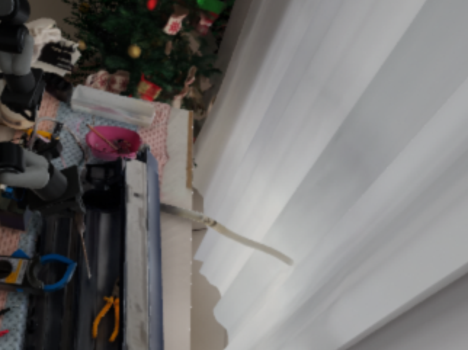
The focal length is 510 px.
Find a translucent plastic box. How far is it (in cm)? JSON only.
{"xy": [80, 95], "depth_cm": 130.6}
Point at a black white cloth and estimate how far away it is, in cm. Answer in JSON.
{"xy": [47, 53], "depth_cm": 147.3}
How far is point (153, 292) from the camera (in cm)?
97.0
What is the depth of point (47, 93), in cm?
133.3
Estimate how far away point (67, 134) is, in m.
1.282
